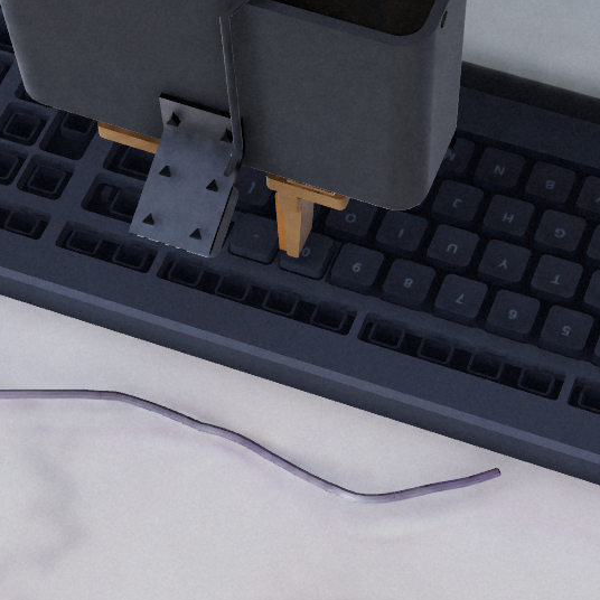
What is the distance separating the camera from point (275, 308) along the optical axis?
0.755 m

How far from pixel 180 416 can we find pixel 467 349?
0.102 m

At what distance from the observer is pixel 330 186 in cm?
66.5

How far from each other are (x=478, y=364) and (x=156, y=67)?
166 millimetres

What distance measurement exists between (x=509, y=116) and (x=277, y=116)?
0.523ft

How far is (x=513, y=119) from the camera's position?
77.7 cm

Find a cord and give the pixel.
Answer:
[290,468]

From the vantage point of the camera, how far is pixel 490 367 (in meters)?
0.733

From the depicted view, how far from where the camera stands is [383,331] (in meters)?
0.741

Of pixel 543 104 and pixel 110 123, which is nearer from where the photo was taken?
pixel 110 123

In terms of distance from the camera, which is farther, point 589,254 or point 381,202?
point 589,254

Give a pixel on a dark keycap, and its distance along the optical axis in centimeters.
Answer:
(262, 235), 75.3 centimeters

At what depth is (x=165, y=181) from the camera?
665mm

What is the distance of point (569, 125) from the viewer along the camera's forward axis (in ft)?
2.542

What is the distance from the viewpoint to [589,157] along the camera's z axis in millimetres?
767

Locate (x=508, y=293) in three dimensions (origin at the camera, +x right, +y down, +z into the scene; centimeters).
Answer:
(7.2, -0.2, 73.5)

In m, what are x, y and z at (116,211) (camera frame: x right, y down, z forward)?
(-0.067, -0.032, 0.774)

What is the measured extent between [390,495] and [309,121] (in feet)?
0.470

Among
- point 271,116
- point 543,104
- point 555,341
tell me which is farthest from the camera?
point 543,104
